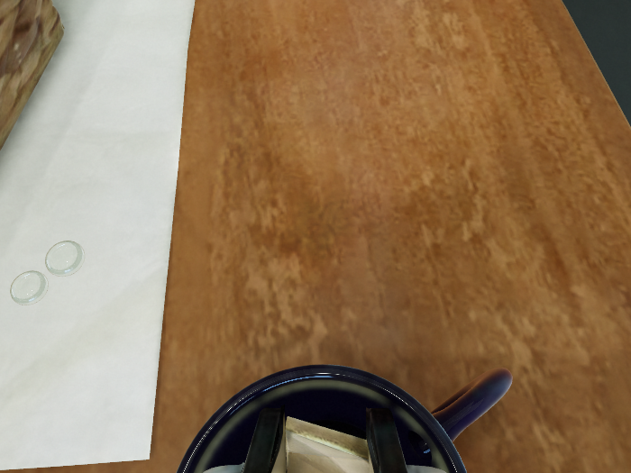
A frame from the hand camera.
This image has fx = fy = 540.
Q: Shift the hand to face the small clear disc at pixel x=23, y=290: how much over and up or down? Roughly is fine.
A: 0.15 m to the left; 0.02 m up
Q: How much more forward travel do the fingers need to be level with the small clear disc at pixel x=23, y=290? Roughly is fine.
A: roughly 0.10 m
